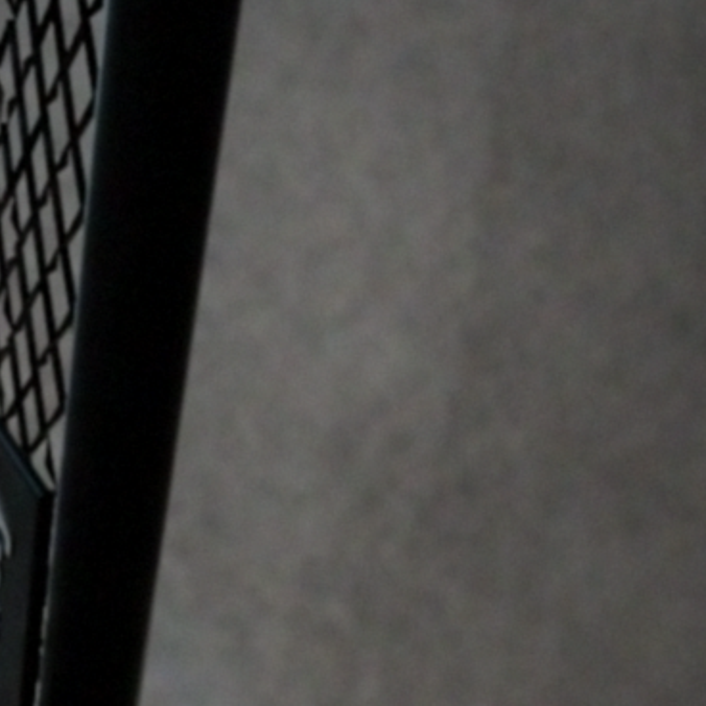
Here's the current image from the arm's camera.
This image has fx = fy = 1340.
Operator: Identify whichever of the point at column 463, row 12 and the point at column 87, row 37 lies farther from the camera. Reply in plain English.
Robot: The point at column 463, row 12, by depth.
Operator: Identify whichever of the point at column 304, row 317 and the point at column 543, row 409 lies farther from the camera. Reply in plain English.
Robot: The point at column 304, row 317, by depth.
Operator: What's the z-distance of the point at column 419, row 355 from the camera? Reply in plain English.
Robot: The depth is 12.4 cm.
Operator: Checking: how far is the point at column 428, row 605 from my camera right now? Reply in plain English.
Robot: The point at column 428, row 605 sits about 12.6 cm away.
